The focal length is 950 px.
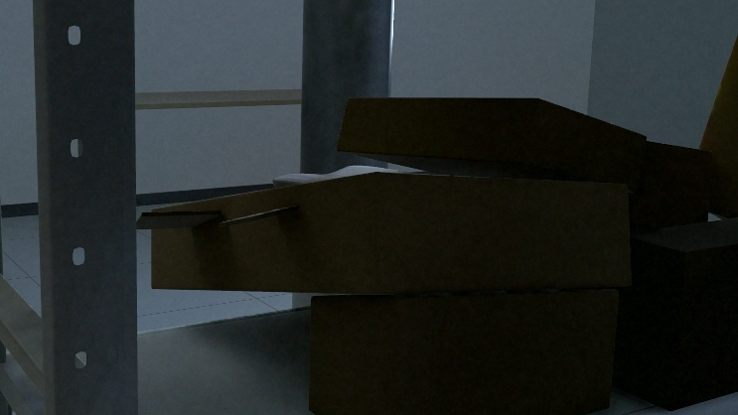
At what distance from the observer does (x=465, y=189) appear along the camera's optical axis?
0.716 meters

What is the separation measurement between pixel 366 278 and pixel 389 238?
0.109ft

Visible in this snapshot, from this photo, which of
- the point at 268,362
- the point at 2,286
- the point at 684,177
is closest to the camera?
the point at 2,286

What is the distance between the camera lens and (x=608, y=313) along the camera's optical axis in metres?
0.798

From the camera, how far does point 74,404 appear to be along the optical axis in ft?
1.726

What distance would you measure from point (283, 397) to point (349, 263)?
7.35 inches

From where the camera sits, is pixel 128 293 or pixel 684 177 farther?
pixel 684 177

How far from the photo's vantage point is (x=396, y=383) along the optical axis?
0.683 meters

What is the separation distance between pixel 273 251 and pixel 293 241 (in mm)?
34

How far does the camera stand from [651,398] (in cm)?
83.7

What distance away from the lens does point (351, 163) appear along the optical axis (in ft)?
5.334

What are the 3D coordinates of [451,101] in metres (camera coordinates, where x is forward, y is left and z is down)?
(0.856, -0.074, -0.095)

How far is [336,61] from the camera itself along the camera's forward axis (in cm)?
159.2

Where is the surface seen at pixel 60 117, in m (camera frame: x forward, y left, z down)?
(0.493, 0.164, -0.048)

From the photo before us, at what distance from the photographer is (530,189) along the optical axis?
755 mm

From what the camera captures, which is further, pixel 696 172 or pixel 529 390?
pixel 696 172

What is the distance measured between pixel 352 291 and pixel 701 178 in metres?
0.450
